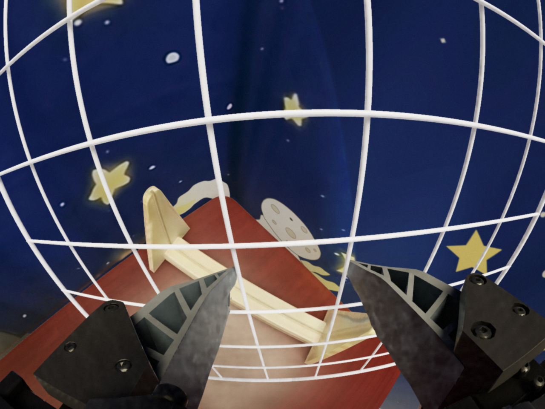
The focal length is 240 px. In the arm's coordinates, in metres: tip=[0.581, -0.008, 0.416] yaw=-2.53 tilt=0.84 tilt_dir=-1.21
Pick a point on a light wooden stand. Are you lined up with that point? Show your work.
Light wooden stand: pixel (158, 217)
Going straight down, the gripper lands at: (234, 328)
Gap right in the image ~ -0.138 m
Gap up in the image ~ 0.144 m
Image right, in the arm's axes = (cos(yaw), sin(yaw)) = (cos(-2.53), sin(-2.53)) = (-0.819, -0.574)
Image up, in the arm's axes = (-sin(yaw), cos(yaw)) = (0.574, -0.819)
Move = gap right * image right + gap up * image up = -0.138 * (-0.819, -0.574) + 0.144 * (0.574, -0.819) = (0.196, -0.039) m
Target = tip + move = (0.581, -0.008) + (0.196, -0.039) = (0.777, -0.047) m
Length of the move = sqrt(0.196**2 + (-0.039)**2) = 0.200 m
Lined up (within 0.02 m)? 0.200 >= 0.02, so no
